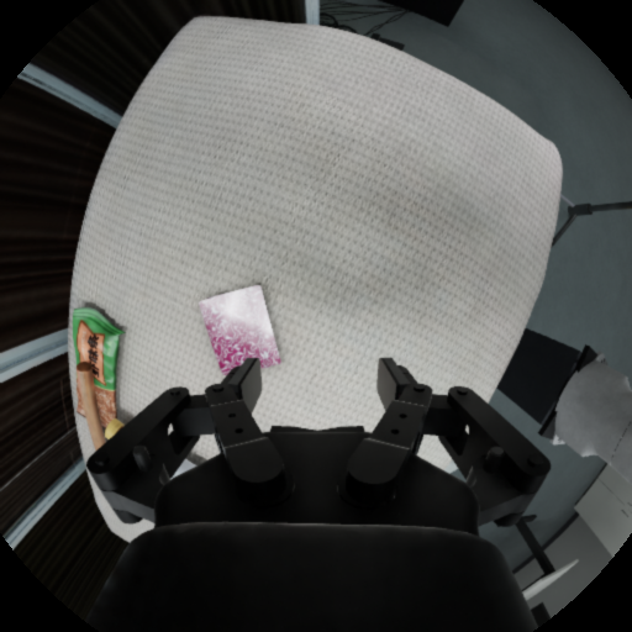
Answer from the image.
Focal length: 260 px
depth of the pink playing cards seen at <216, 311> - 26.4 centimeters
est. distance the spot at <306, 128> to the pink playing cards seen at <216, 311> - 21.7 centimeters
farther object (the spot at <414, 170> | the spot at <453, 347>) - the spot at <453, 347>
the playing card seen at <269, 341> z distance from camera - 27.1 centimeters
